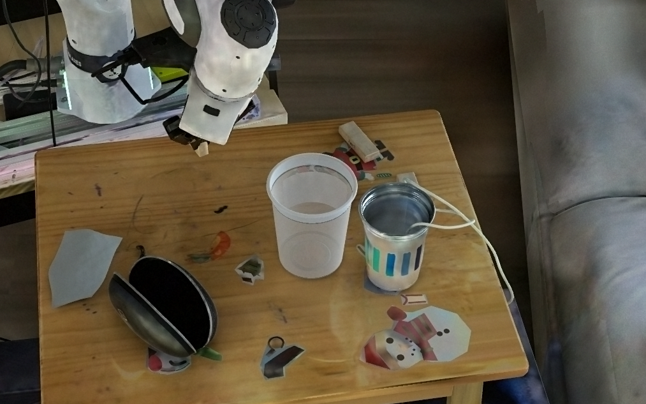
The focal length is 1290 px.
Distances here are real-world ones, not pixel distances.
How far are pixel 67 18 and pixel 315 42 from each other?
152.6cm

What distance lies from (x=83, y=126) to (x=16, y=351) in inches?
16.55

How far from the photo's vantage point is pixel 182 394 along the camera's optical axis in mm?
1584

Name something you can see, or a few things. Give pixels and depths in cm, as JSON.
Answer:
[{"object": "white cable", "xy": [471, 222], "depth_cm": 166.1}, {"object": "black case", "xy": [171, 310], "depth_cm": 167.1}, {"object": "white plastic bucket", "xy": [319, 229], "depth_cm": 163.6}, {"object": "grey sheet", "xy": [79, 271], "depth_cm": 169.7}, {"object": "wooden block", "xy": [351, 129], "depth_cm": 190.5}, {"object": "silver tumbler", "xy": [379, 217], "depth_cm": 170.2}]

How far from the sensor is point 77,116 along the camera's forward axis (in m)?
2.234

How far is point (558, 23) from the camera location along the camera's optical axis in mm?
3139

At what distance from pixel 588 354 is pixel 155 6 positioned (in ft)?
3.562

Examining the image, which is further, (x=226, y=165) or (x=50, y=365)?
(x=226, y=165)

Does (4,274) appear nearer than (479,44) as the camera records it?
Yes

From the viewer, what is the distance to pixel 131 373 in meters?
1.605

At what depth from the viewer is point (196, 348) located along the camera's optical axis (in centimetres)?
161.7

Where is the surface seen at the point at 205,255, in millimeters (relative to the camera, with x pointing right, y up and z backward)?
(-159, -73, -1744)

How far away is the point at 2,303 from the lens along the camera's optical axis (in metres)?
2.892

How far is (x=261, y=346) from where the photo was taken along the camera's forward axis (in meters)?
1.637

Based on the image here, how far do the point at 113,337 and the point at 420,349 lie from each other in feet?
1.286

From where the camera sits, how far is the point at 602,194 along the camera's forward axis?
2.777 metres

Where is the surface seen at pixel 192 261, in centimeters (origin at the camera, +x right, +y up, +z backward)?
(-17.6, -8.0, -173.7)

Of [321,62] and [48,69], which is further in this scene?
[321,62]
